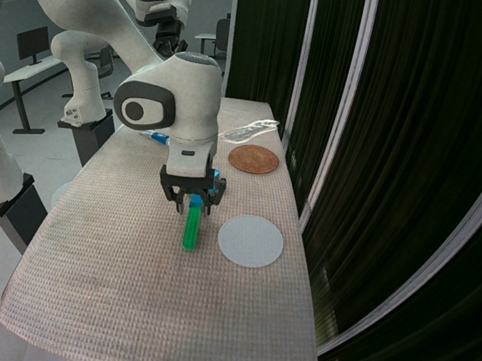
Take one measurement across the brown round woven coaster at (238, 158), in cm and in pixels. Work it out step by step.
Real size ≈ 16.7 cm
Edge pixels: (227, 159), (278, 159)
Apparent size = 278 − 227 = 51 px
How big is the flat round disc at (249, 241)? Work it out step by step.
Real size ≈ 14.5 cm
Edge pixels: (218, 241), (283, 241)
Apparent size = 283 − 218 = 65 px
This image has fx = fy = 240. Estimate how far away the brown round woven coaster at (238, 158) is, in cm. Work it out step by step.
Depth = focal length × real size ÷ apparent size = 240 × 16.7 ÷ 51 = 78.6 cm
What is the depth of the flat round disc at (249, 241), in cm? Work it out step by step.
Depth = focal length × real size ÷ apparent size = 240 × 14.5 ÷ 65 = 53.5 cm
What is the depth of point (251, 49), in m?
1.314
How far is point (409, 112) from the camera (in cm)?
37.7
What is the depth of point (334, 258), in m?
0.649
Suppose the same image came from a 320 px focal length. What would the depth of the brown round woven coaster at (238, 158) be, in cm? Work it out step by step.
Depth = focal length × real size ÷ apparent size = 320 × 16.7 ÷ 51 = 104.8 cm
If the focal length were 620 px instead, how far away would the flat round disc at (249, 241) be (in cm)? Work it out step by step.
Depth = focal length × real size ÷ apparent size = 620 × 14.5 ÷ 65 = 138.3 cm
